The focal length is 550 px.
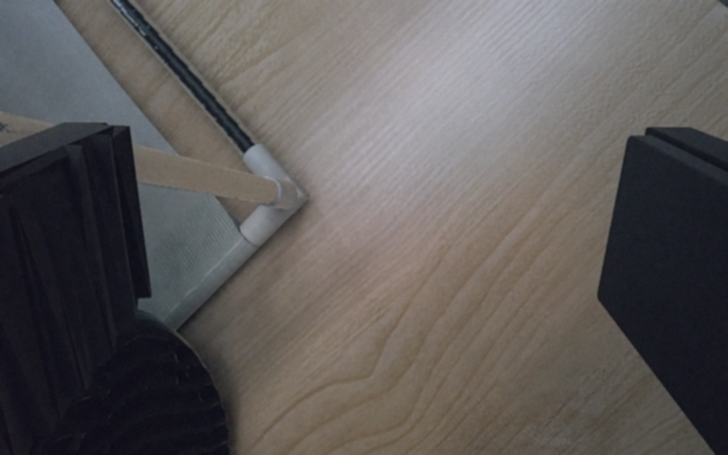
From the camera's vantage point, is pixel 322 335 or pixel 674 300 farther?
pixel 322 335

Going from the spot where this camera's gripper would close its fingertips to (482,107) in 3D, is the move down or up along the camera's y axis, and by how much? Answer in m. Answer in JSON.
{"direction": "up", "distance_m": 0.048}

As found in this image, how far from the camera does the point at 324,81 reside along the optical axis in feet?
0.784

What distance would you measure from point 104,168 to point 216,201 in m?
0.173

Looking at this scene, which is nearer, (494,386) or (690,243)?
(690,243)

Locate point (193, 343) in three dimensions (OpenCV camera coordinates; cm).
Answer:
(-7.8, 5.4, 25.2)

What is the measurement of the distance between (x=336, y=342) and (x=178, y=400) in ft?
0.220

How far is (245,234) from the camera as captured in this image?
235 mm

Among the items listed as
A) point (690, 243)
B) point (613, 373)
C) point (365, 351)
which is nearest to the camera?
point (690, 243)

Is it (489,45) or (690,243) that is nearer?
(690,243)

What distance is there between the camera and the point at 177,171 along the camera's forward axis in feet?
0.483

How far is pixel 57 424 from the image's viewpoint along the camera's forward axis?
0.567 feet

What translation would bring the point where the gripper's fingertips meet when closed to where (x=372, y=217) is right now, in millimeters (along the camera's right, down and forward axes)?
(2, -3, 149)

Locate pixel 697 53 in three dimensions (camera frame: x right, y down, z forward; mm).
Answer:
(125, -65, 205)

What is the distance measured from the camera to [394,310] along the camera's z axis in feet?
0.757

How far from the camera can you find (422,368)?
0.228m

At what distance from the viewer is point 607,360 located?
0.693 ft

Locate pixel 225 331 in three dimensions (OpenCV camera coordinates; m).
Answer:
(-0.063, 0.047, 0.249)

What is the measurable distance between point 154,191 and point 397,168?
112mm

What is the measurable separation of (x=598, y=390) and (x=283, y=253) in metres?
0.140

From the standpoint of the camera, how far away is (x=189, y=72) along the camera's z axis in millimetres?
244

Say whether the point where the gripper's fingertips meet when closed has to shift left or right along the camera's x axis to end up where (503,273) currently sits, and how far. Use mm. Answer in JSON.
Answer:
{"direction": "right", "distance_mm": 55}

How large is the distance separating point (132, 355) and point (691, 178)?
0.188m

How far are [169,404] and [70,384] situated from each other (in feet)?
0.518

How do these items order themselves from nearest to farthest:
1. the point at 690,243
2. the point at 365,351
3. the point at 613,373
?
the point at 690,243 → the point at 613,373 → the point at 365,351

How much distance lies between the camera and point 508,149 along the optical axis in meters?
0.221

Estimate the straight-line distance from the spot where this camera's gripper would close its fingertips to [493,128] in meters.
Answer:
0.152
